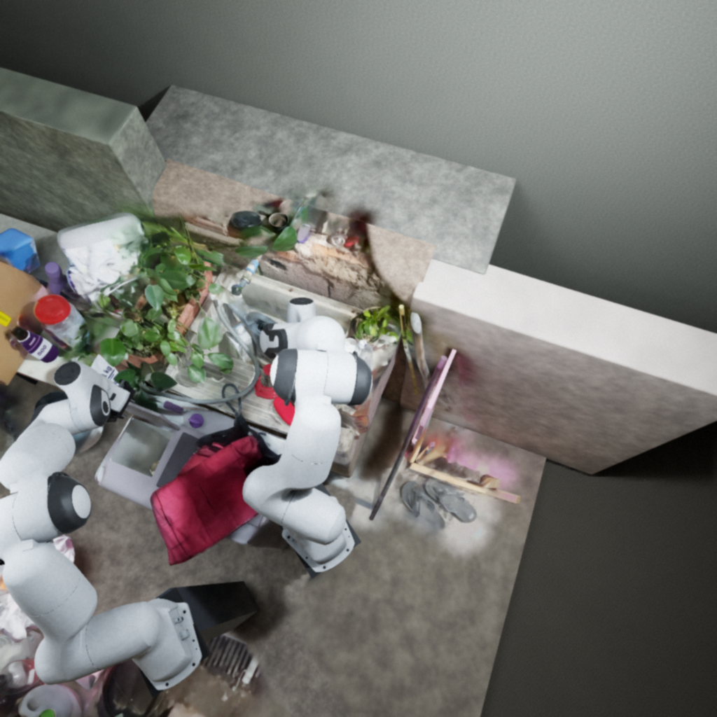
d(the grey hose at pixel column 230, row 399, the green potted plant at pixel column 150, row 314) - 0.4 meters
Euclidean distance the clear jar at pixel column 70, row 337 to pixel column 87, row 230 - 0.4 meters
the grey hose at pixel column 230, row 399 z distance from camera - 1.7 meters
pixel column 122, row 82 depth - 2.0 meters
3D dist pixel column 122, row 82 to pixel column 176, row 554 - 1.8 meters
